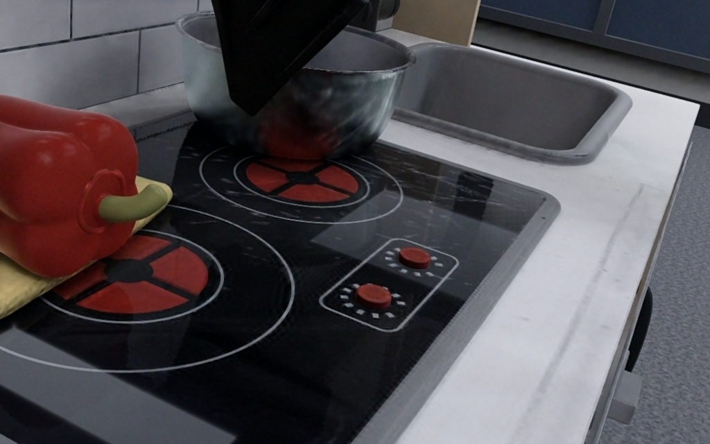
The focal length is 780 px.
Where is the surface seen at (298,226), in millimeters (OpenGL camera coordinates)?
(-22, -2, -305)

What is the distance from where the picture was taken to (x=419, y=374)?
0.749ft

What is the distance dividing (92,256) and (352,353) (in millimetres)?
83

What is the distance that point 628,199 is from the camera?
409 mm

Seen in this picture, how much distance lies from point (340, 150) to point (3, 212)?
0.178m

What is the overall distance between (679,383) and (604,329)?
51.55 inches

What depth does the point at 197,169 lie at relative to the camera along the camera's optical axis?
1.113 ft

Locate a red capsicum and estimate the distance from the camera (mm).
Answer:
(72, 218), 220 mm

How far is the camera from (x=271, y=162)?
0.360 meters

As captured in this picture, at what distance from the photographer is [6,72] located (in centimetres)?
34.6

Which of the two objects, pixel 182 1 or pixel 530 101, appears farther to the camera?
pixel 530 101

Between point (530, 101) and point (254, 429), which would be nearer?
point (254, 429)

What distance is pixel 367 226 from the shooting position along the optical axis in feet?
1.034

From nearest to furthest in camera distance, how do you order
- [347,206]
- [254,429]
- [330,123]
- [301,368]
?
[254,429] → [301,368] → [347,206] → [330,123]

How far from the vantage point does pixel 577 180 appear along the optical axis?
1.387ft

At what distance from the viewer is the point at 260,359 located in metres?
0.223

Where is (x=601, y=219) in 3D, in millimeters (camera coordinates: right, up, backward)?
(119, 1, -377)

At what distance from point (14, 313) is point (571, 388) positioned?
167 mm
